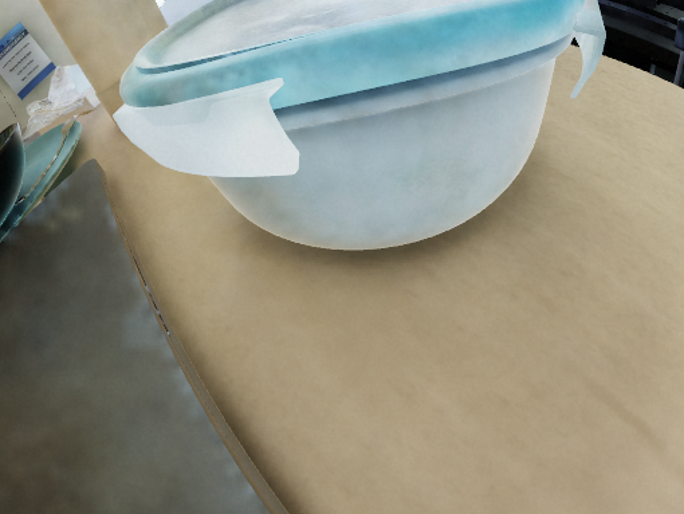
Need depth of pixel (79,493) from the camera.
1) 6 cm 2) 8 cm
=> 2
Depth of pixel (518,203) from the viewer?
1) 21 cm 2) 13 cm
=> 2
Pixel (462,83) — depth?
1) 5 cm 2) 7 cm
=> 2
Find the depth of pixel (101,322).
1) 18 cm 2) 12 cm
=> 2
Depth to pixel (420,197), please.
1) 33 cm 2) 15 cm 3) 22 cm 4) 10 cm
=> 4
